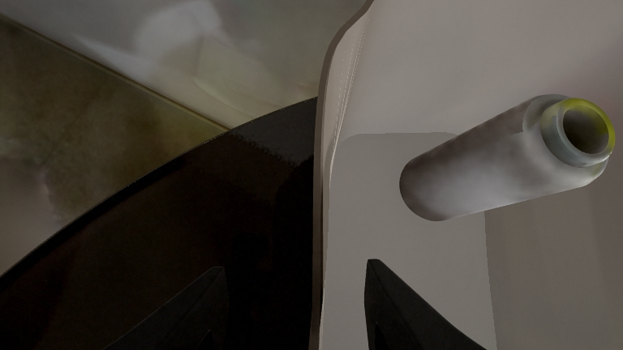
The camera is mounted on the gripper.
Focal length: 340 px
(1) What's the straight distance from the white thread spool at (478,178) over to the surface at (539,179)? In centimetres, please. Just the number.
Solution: 2.7
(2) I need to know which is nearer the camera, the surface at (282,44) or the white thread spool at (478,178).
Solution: white thread spool at (478,178)
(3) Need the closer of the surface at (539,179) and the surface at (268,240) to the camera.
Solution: surface at (539,179)
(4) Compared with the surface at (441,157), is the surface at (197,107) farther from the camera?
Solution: yes
